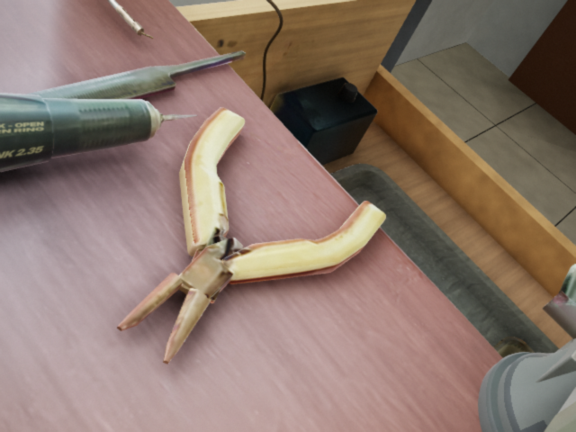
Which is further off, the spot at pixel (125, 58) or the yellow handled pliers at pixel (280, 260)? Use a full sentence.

Comparing the yellow handled pliers at pixel (280, 260) and the spot at pixel (125, 58), the more distant object is the spot at pixel (125, 58).

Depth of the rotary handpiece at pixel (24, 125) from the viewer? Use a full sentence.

The rotary handpiece at pixel (24, 125) appears at a camera distance of 0.21 meters.

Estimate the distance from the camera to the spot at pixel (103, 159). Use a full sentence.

From the viewpoint of this photo, the spot at pixel (103, 159) is 0.25 meters away.

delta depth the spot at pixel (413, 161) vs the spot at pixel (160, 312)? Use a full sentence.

The range offset of the spot at pixel (413, 161) beyond the spot at pixel (160, 312) is 0.41 meters.

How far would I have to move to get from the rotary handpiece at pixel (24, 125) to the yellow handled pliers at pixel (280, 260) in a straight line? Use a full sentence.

Going straight from the rotary handpiece at pixel (24, 125) to the yellow handled pliers at pixel (280, 260) covers 0.10 meters.

